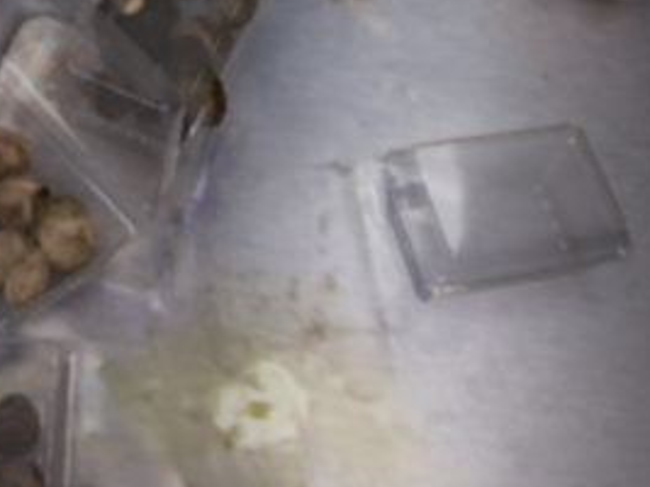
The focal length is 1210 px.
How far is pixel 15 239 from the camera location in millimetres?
752

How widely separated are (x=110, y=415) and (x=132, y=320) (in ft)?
0.218

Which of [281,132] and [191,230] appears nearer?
[191,230]

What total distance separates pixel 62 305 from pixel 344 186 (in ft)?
0.717

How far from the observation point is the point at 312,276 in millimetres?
824

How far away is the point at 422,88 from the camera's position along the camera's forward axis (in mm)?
929

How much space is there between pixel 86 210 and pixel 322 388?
0.618 ft

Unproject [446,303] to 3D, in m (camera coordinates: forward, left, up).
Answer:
(0.835, -0.084, -0.041)

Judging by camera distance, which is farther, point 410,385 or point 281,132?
point 281,132

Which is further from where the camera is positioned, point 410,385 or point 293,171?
point 293,171

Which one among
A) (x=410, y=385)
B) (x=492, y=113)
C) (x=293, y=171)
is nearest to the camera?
(x=410, y=385)

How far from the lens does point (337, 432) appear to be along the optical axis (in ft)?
2.526

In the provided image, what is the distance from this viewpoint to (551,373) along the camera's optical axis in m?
0.824

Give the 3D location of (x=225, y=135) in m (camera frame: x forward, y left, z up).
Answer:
(0.869, 0.071, 0.077)

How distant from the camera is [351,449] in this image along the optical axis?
76.6cm

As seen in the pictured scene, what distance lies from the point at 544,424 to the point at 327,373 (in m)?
0.149

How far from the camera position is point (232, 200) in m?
0.842

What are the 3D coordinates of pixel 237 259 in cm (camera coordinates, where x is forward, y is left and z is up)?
(81.9, 5.9, -1.1)

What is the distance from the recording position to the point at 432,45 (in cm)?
95.4

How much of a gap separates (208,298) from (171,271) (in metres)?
0.030

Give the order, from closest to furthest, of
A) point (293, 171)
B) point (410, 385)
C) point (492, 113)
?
point (410, 385) < point (293, 171) < point (492, 113)

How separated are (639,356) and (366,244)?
207 mm

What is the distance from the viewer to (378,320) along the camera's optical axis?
0.817 meters
